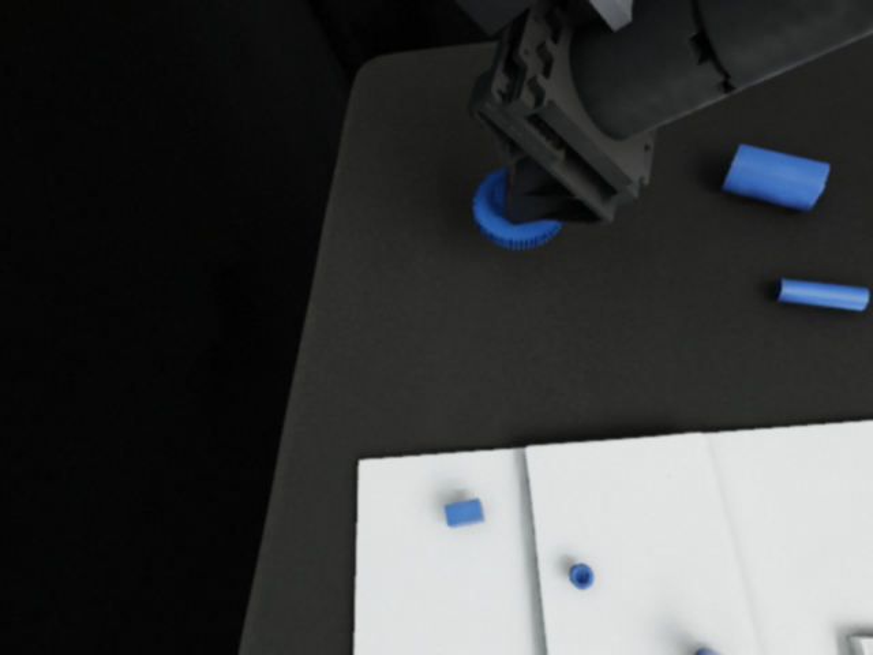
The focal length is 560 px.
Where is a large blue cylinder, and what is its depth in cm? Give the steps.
Pixel: (805, 187)
Edge pixels: (769, 201), (781, 152)
Size in pixels = √((781 − 769)² + (201 − 152)²) = 50 px
Real size ≈ 3.3 cm
Depth = focal length × real size / size in pixels = 560 × 3.3 / 50 = 37.0 cm
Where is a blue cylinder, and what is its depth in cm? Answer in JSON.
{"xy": [858, 298], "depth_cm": 35.1}
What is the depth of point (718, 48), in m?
0.205
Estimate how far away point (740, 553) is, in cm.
31.4
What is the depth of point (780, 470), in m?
0.327
